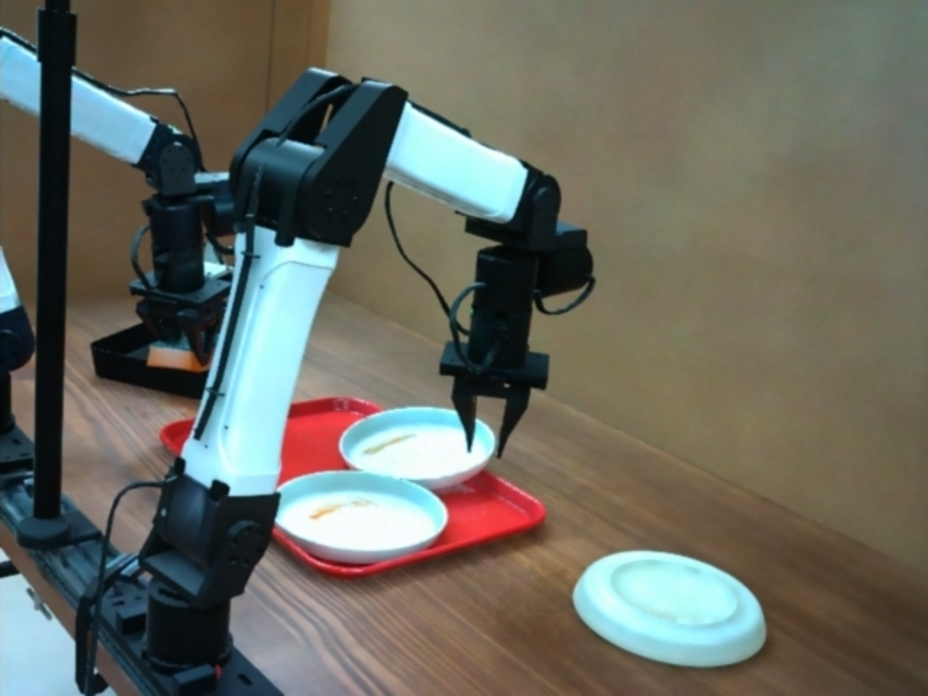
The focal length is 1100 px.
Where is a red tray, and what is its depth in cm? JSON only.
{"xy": [493, 515], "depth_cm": 121.3}
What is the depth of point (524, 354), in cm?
103.6
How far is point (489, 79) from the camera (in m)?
1.663
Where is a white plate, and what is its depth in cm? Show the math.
Position in the image: (699, 632)
Edges: (575, 584), (765, 632)
Span in the image = √((765 - 575)² + (632 - 584)²) = 196 px
Real span ≈ 17.9 cm
Depth = focal length × real span / span in the image = 1100 × 17.9 / 196 = 100.5 cm
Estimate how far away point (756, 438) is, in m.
1.357
